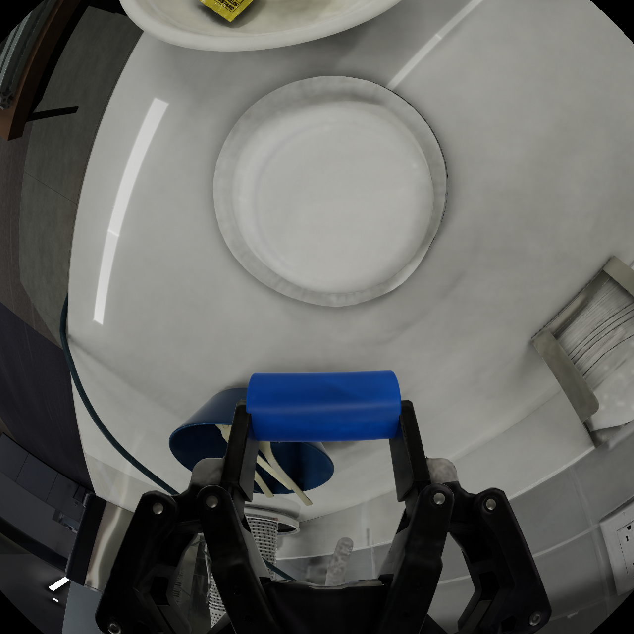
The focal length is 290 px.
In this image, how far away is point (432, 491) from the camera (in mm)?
75

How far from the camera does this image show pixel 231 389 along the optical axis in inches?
10.93

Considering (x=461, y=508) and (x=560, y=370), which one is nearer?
(x=461, y=508)

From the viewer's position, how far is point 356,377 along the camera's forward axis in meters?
0.11

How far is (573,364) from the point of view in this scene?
186mm

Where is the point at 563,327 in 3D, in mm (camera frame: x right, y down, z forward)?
(246, 11, 214)

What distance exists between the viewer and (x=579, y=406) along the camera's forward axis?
0.16 meters

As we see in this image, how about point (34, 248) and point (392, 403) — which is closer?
point (392, 403)

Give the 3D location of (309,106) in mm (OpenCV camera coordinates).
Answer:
(-4, -106, 119)

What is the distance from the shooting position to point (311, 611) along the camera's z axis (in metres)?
0.05

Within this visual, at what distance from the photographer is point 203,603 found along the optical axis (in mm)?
790

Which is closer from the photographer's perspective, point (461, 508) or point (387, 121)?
point (461, 508)

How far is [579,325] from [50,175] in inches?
70.09

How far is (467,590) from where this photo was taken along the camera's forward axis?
0.25m

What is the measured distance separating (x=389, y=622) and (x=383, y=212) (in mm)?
166

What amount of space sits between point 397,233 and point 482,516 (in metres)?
0.14

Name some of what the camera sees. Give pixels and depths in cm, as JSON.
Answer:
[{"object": "napkin holder", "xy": [572, 379], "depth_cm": 18.1}, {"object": "blue cylinder", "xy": [302, 408], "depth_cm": 10.4}]

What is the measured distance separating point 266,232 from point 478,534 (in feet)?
0.56
